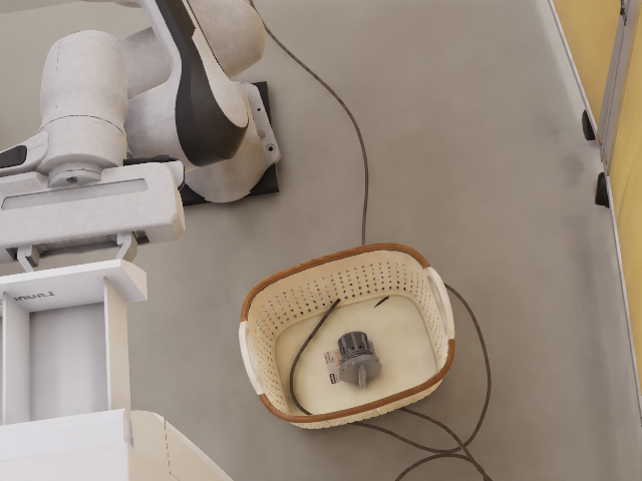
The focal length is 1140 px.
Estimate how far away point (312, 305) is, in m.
1.77
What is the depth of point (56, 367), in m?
0.99
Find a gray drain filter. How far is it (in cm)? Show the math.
Pixel: (348, 372)
Endpoints: (342, 335), (366, 380)
Apparent span = sqrt((366 - 342)^2 + (380 - 335)^2) = 51 px
Physical span: about 7.8 cm
Distance = focal length * physical span / apparent span = 1140 * 7.8 / 51 = 174.4 cm
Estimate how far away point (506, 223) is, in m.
1.81
